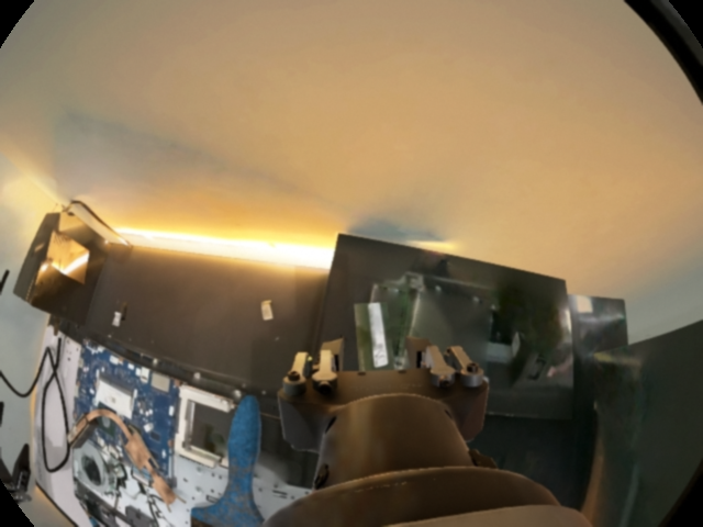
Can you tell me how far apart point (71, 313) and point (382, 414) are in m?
0.431

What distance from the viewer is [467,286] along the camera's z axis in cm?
24.0

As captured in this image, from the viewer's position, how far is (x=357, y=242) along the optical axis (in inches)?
10.42

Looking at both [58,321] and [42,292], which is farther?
[58,321]

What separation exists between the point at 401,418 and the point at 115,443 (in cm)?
36.2

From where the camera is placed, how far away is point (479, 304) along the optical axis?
0.232m

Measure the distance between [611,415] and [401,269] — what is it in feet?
0.942

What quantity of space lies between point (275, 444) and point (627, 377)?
355 millimetres

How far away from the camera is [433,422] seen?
69mm

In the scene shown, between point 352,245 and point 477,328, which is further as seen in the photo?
point 352,245

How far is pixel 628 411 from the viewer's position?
156 millimetres

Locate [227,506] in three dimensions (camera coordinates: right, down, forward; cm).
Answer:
(-11.6, 22.8, 17.9)

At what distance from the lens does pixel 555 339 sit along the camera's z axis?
21.1cm

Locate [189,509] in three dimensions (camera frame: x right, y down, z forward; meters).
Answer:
(-0.171, 0.261, 0.184)

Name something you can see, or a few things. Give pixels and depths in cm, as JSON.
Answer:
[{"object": "blue handled brush", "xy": [238, 445], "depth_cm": 20.5}, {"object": "black looped cable", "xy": [49, 352], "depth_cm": 23.9}, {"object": "green ram module", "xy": [376, 360], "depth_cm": 21.7}, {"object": "dark shiny box", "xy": [66, 259], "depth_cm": 21.0}, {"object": "copper heatsink", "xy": [79, 434], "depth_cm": 18.5}]

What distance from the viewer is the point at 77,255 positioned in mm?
229

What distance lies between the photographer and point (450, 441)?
0.061 meters

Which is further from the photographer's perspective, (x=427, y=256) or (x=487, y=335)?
(x=427, y=256)
